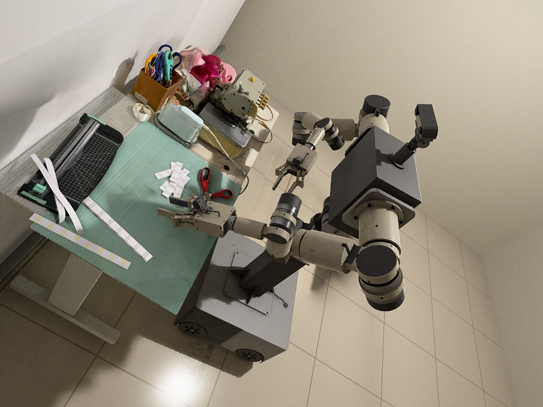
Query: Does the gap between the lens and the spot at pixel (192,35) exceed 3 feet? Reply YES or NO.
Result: YES
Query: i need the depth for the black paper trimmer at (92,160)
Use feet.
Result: About 3.9 feet
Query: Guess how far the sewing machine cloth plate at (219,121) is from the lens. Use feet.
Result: About 5.0 feet
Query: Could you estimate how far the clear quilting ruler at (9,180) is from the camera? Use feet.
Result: About 3.4 feet
